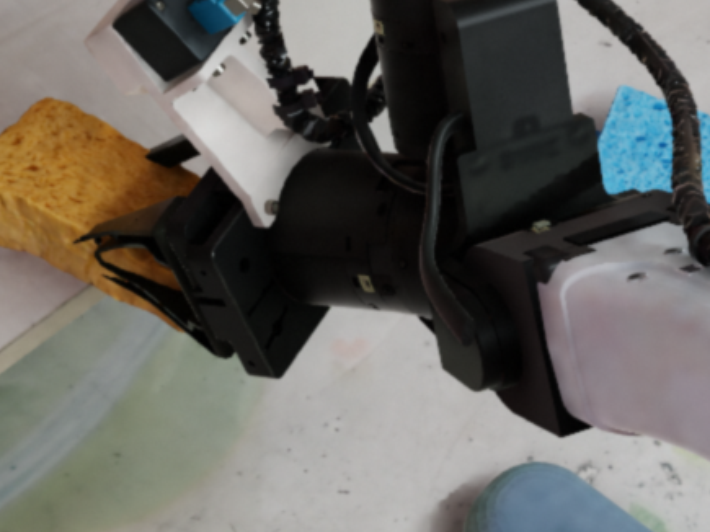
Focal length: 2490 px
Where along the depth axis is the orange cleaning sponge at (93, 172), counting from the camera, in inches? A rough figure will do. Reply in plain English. About 38 inches.
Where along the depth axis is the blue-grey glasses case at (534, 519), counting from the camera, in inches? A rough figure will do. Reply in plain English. About 40 inches.
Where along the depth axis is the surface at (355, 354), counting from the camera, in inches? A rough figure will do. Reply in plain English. About 43 inches.
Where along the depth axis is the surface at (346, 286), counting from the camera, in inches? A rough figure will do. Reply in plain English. About 35 inches.
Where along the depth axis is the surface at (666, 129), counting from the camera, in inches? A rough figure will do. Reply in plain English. About 45 inches.
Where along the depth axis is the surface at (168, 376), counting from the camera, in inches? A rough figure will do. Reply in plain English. About 43 inches.
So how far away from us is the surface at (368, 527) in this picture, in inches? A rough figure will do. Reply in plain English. 41 inches.
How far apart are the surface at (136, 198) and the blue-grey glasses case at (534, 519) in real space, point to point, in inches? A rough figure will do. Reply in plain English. The distance is about 8 inches.
